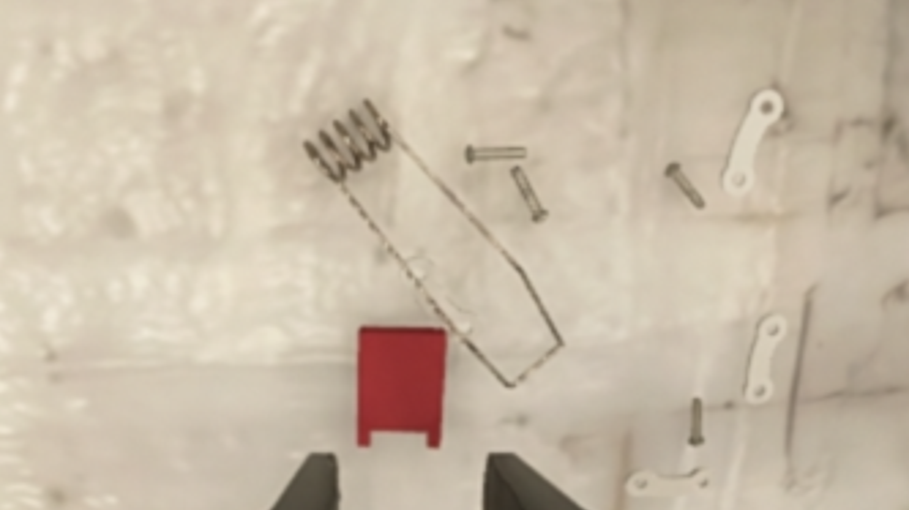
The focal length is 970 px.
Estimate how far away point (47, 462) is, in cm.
20.4
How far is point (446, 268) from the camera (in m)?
0.182
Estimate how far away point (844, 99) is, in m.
0.167
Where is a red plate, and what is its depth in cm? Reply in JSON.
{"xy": [383, 355], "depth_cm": 18.6}
